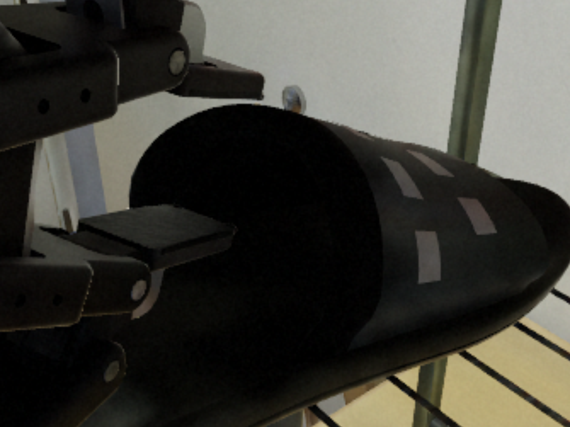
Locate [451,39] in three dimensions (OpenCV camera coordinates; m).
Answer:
(0.217, -0.224, 0.967)

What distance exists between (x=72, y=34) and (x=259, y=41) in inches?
47.44

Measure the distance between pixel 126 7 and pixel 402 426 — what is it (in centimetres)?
71.6

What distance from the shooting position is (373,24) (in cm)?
107.9

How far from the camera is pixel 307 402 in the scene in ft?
0.77

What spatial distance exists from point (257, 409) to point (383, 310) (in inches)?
1.91

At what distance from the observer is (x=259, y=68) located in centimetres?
134.2

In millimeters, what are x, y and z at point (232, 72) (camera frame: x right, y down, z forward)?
(-11, -33, 183)

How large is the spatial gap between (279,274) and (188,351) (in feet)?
0.18

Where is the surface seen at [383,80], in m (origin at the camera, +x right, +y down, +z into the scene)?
(0.146, -0.191, 1.094)

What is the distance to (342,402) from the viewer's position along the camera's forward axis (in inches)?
57.10

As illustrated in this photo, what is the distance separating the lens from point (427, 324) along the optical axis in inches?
9.94

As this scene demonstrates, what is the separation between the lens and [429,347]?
24.7 cm

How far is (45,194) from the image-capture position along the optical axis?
2001 mm

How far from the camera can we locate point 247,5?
1.31 metres

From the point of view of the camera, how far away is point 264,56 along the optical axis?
1319 mm
